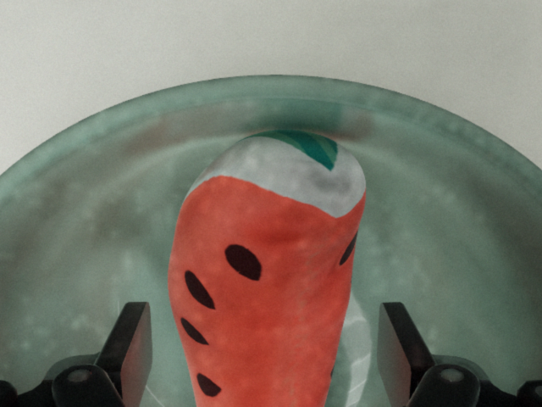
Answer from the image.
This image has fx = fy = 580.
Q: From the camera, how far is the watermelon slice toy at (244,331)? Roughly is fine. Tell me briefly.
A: Estimated at 6 inches.
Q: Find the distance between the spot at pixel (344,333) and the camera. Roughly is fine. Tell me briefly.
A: About 8 inches.
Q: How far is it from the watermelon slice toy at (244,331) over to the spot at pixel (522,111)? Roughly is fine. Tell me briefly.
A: ~5 inches
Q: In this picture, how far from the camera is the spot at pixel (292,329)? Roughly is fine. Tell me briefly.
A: Maybe 6 inches.
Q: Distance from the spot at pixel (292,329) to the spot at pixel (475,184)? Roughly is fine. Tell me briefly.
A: Best guess: 2 inches.
